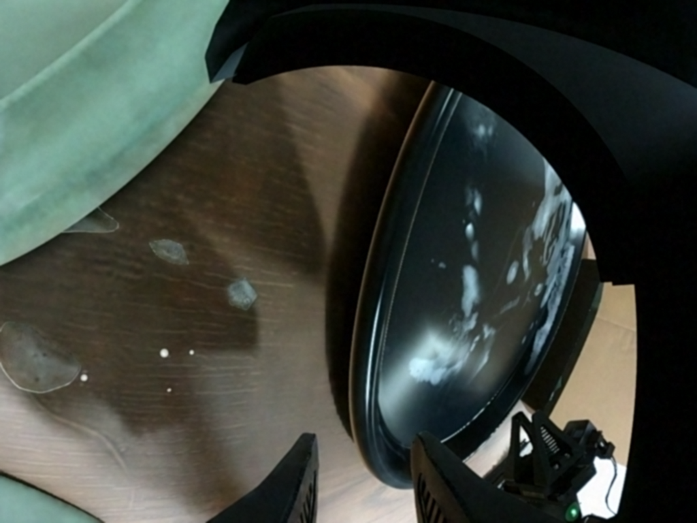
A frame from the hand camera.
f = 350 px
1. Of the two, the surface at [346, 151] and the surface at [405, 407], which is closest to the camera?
The surface at [346, 151]
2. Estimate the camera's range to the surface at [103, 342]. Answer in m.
About 0.076m
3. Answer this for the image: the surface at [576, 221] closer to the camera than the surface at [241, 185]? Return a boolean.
False
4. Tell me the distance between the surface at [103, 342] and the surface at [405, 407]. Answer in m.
About 0.162m
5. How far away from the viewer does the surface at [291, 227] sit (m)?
About 0.108m
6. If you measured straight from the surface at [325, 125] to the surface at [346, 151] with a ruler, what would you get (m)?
About 0.012m
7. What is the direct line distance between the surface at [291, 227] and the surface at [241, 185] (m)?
About 0.022m
